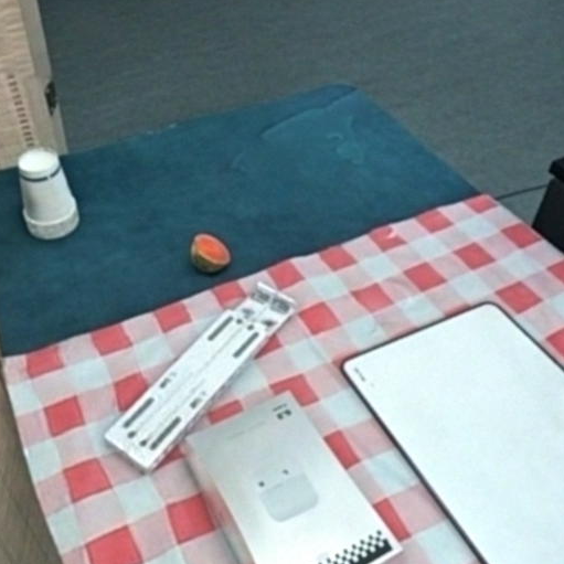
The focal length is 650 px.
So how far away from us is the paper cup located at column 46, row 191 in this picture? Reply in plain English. Roughly 84.0 cm from the viewpoint.
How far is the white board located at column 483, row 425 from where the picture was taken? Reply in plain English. It's 72.1 cm away.
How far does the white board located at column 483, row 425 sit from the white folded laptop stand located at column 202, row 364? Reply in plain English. Around 30.7 cm.
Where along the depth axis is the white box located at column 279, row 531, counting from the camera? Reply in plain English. 58.3 cm, roughly.
